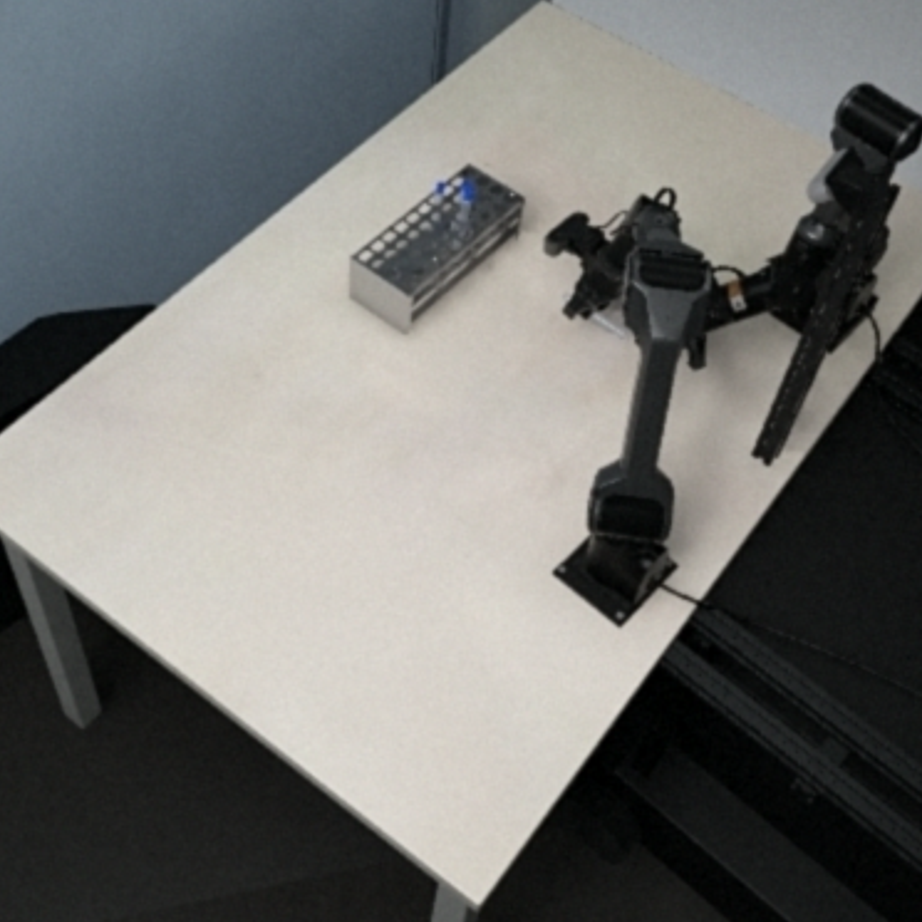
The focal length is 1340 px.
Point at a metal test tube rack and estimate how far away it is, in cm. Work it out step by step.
Location: (432, 263)
Endpoints: (364, 307), (505, 185)
Apparent size = sqrt((505 - 364)^2 + (307 - 185)^2) = 186 px
Actual size ≈ 29.1 cm
Distance from the camera = focal length * actual size / apparent size = 1340 * 29.1 / 186 = 209.6 cm
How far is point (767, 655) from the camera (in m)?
1.664
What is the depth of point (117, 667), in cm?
236.5
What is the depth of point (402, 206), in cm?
210.0
